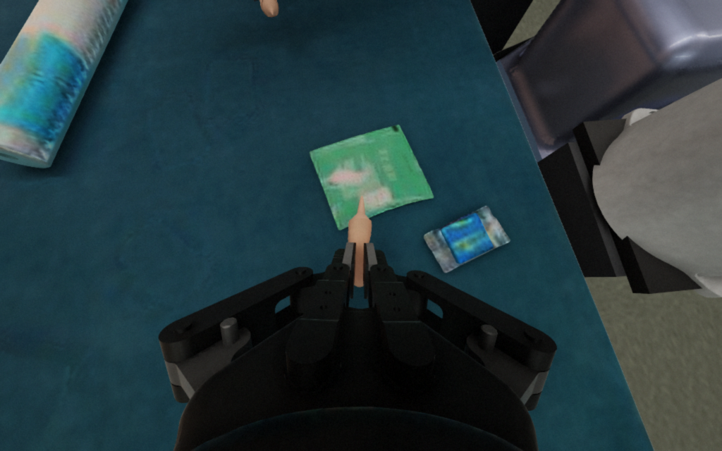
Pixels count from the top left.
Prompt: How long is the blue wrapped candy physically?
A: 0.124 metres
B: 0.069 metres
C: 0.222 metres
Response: B

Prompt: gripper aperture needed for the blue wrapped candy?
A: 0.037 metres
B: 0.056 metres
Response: A

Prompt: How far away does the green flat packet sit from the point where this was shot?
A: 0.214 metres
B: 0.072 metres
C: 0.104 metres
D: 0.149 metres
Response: A

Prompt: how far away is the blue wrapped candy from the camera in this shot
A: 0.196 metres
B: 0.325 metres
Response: A

